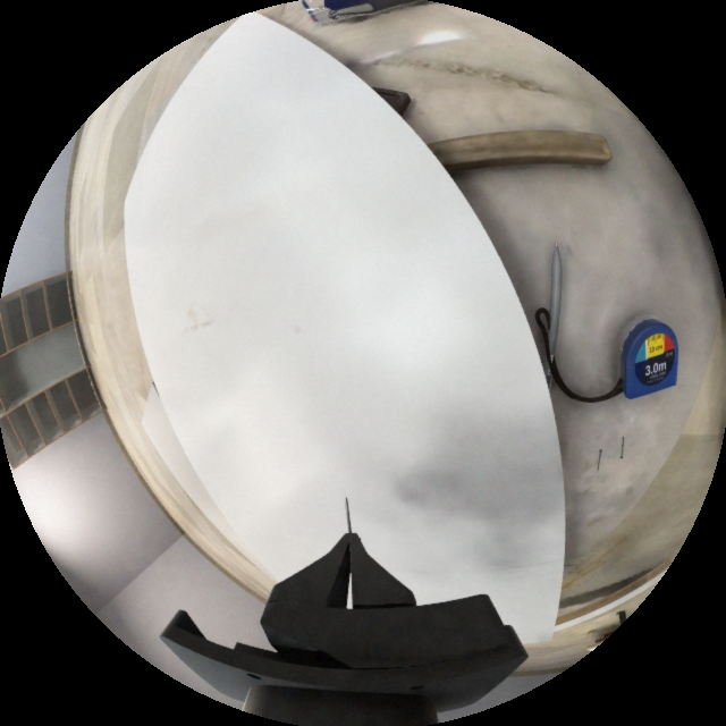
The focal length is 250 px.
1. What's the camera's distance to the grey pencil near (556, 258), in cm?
~13.6 cm
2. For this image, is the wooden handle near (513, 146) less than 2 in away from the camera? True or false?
false
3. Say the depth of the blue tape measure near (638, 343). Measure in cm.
~10.5 cm
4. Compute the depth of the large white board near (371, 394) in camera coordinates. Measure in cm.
~14.4 cm
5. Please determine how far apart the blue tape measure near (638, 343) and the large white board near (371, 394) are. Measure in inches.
~7.9 in
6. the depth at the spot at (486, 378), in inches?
~4.4 in
